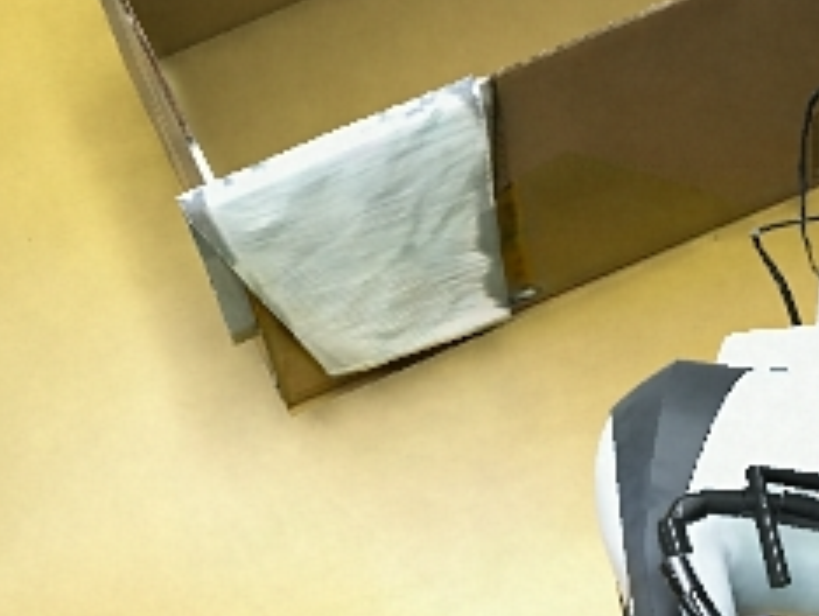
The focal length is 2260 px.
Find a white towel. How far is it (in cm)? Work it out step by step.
Pixel: (320, 253)
Edges: (217, 302), (492, 196)
Size in the image = sqrt((492 - 217)^2 + (302 - 196)^2) = 295 px
True size ≈ 19.3 cm
Depth = focal length * true size / size in the image = 2260 * 19.3 / 295 = 147.9 cm
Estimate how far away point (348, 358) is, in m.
1.541
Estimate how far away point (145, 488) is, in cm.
158.1
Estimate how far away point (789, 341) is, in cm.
99.8
